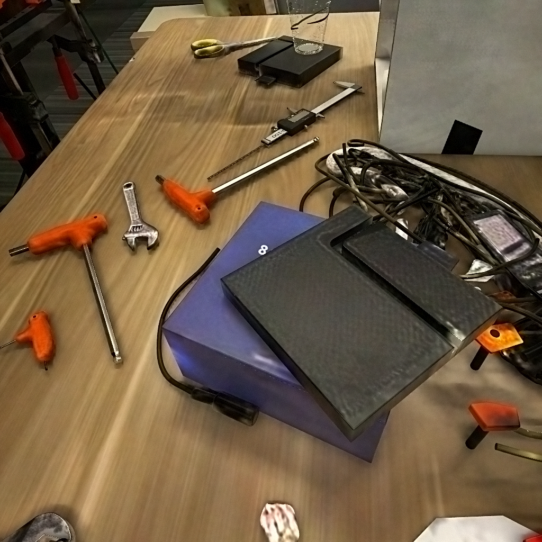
| estimated depth of the black cable at pixel (232, 408) | 35 cm |
| the black slab at pixel (345, 349) depth | 28 cm |
| nearest to cam (the small crumpled wrapper at pixel (271, 523)|the spot at (180, 44)) | the small crumpled wrapper at pixel (271, 523) |
| sensor-to-spot at (343, 502) distance | 31 cm |
| depth reading for the spot at (98, 102) | 78 cm |
| the spot at (536, 240) distance to camera | 43 cm |
| distance from the black slab at pixel (345, 349) to the small crumpled wrapper at pixel (271, 523) | 14 cm |
| real distance the spot at (372, 345) to the black cable at pixel (232, 408) | 14 cm |
